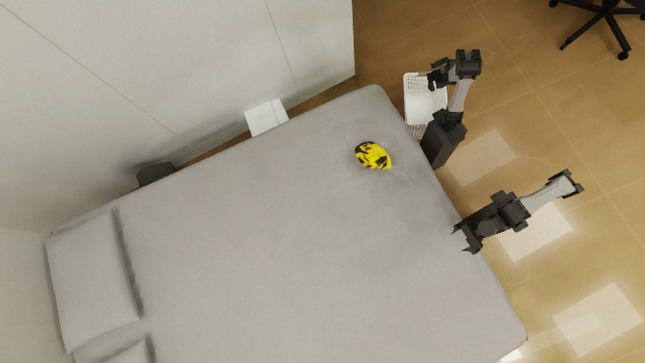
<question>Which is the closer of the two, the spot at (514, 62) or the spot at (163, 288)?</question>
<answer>the spot at (163, 288)</answer>
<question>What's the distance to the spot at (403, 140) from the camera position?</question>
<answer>approximately 1.74 m</answer>
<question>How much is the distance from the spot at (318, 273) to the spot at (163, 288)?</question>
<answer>approximately 0.78 m</answer>
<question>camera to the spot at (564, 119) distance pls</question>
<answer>approximately 2.24 m</answer>
